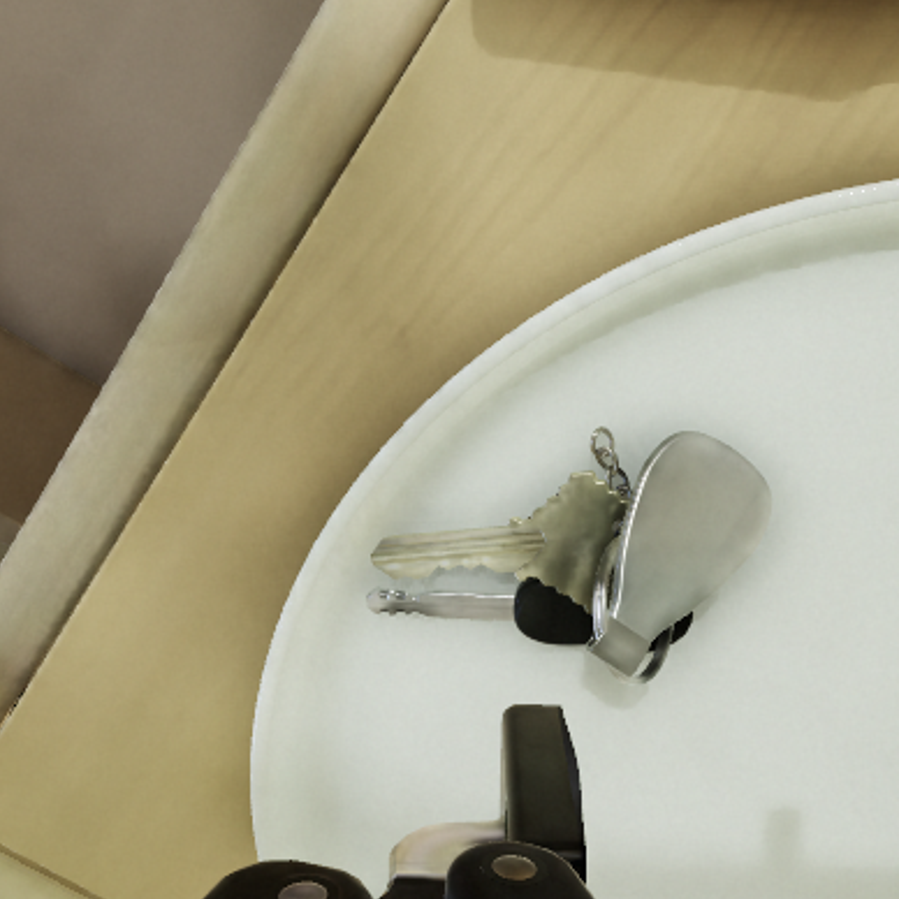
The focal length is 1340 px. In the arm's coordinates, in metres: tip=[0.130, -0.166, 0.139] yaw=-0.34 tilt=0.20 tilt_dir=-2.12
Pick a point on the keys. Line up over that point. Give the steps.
Keys: at (714, 515)
Where the gripper would land: (686, 507)
Offset right in the image ≈ 0.006 m
Offset up in the image ≈ -0.001 m
Image right, in the arm's axes = (cos(yaw), sin(yaw)) = (cos(-0.34), sin(-0.34)) = (0.943, -0.333)
Image up, in the arm's axes = (-sin(yaw), cos(yaw)) = (0.333, 0.943)
Move = offset right · image right + offset up · image up = 0.006 · (0.943, -0.333) + (-0.001) · (0.333, 0.943) = (0.005, -0.003) m
New position = tip + move = (0.130, -0.166) + (0.005, -0.003) = (0.135, -0.169) m
Distance to move = √(0.005² + (-0.003)²) = 0.006 m
Lined up before the move (within 0.02 m)? 0.006 < 0.02, so yes
